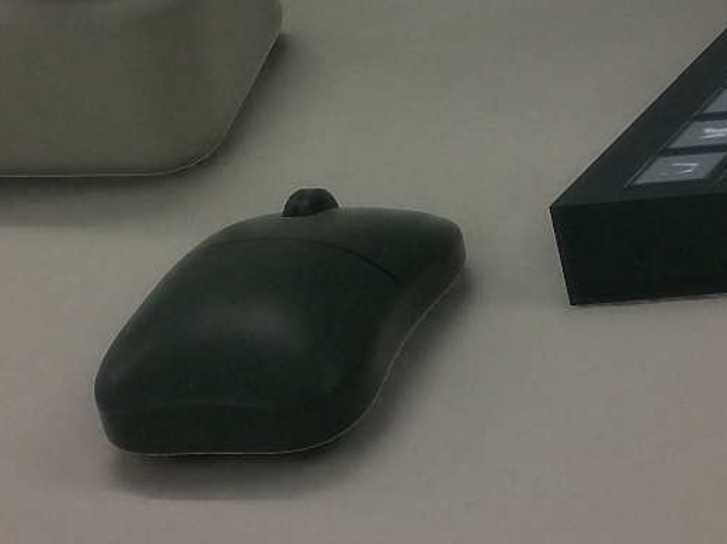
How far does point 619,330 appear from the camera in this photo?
2.881 ft

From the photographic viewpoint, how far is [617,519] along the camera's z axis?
2.678 feet

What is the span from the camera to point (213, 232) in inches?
37.56

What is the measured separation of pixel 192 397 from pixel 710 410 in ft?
0.316

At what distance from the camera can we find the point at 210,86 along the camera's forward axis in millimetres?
979

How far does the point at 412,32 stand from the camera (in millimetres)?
1022

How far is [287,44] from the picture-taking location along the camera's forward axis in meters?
1.030

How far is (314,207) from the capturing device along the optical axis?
2.950ft

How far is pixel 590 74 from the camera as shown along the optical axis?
3.222 feet

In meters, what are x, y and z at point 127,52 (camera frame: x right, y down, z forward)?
(-0.050, -0.046, 0.965)

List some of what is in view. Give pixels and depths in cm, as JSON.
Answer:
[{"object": "mouse", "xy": [257, 320], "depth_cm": 85.9}]

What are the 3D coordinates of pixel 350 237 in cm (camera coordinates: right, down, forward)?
(-0.2, -0.7, 88.4)
